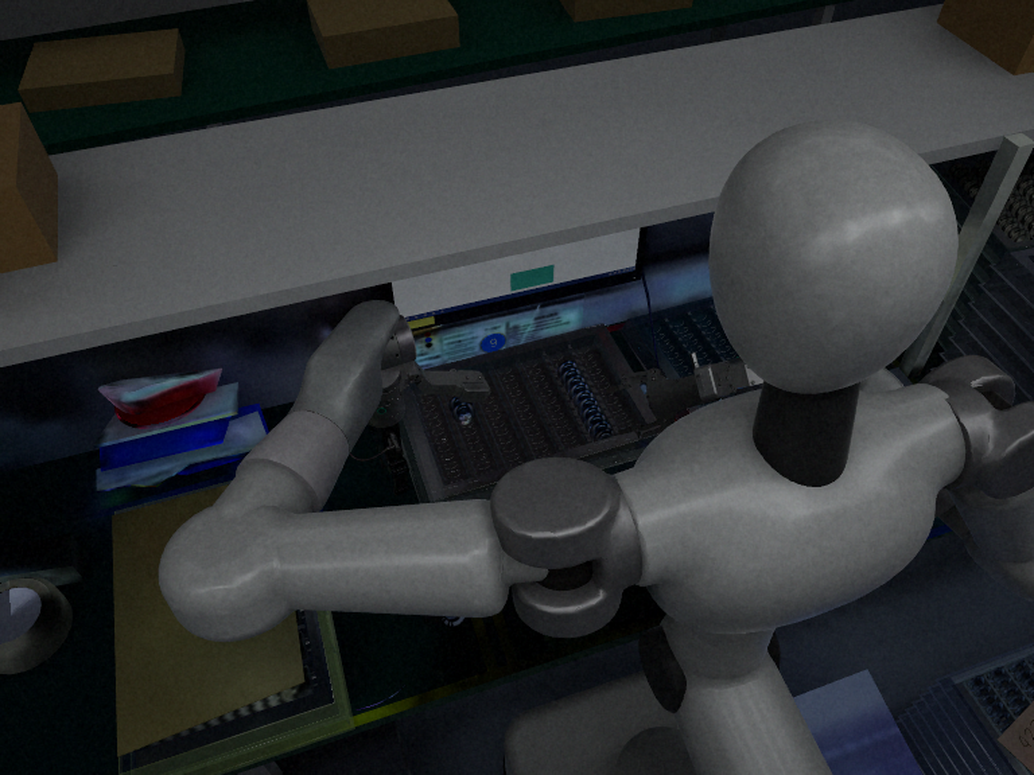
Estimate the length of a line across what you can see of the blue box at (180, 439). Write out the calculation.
Physical size: about 19.6 cm
Opposite edges: (99, 459), (227, 429)
Size in the image = sqrt((227 - 99)^2 + (459 - 429)^2) = 131 px
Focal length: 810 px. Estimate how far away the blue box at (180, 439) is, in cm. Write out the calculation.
Depth = focal length * physical size / size in the image = 810 * 19.6 / 131 = 121.2 cm
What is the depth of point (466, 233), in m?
0.943
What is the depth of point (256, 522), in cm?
71.2
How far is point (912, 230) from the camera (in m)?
0.502
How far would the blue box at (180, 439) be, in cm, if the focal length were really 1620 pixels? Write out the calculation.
Depth = focal length * physical size / size in the image = 1620 * 19.6 / 131 = 242.4 cm
